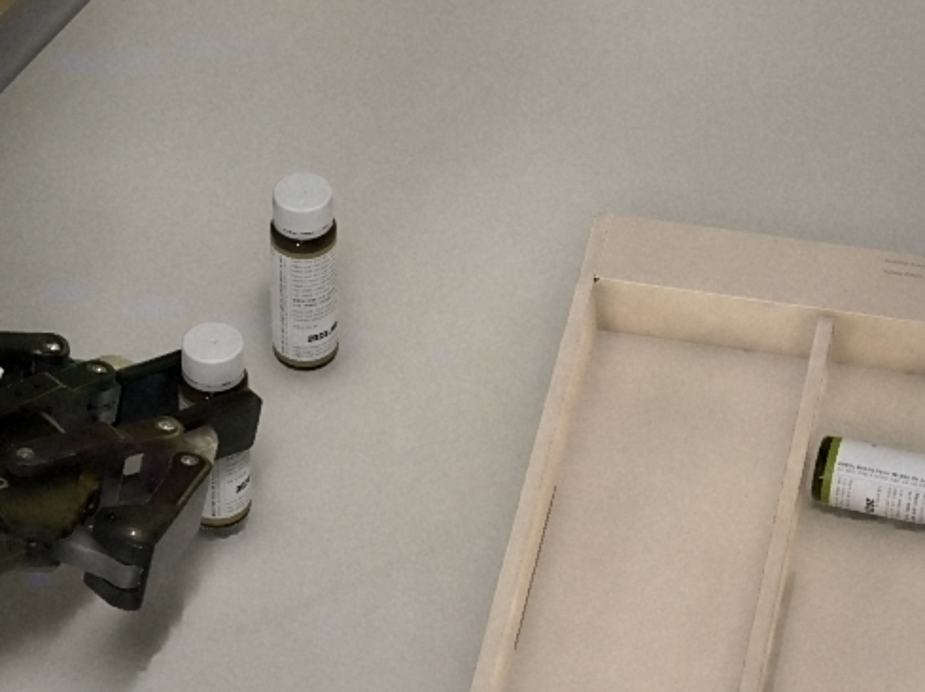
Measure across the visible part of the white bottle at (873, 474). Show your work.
Real size: about 2.4 cm
Edges: (866, 512), (879, 444)
Apparent size = sqrt((879 - 866)^2 + (512 - 444)^2) = 69 px
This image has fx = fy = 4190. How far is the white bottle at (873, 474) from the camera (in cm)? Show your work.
Depth = focal length * real size / apparent size = 4190 * 2.4 / 69 = 145.7 cm
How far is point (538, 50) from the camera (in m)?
1.652
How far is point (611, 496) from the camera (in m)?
1.472
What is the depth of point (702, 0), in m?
1.673
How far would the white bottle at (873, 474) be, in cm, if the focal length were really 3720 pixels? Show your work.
Depth = focal length * real size / apparent size = 3720 * 2.4 / 69 = 129.4 cm
